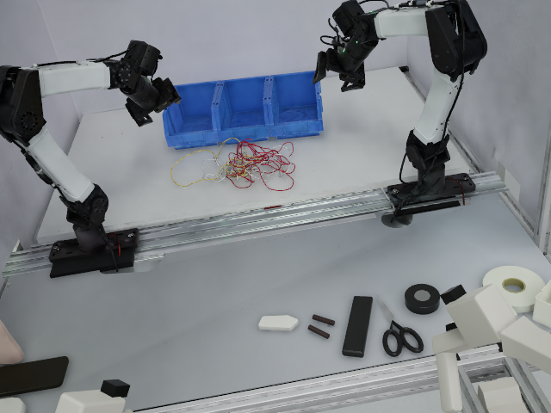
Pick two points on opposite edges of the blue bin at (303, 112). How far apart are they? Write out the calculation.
Physical size ≈ 15.4 cm
Opposite edges: (267, 108), (321, 102)
Size in pixels = √((321 - 267)² + (108 - 102)²) = 54 px
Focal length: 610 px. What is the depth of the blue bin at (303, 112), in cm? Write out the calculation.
Distance from the camera = focal length × physical size / size in pixels = 610 × 15.4 / 54 = 174.0 cm
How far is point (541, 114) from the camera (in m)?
1.244
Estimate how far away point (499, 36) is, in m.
1.372
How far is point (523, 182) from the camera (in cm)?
139.0
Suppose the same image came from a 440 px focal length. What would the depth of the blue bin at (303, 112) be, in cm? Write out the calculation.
Distance from the camera = focal length × physical size / size in pixels = 440 × 15.4 / 54 = 125.5 cm
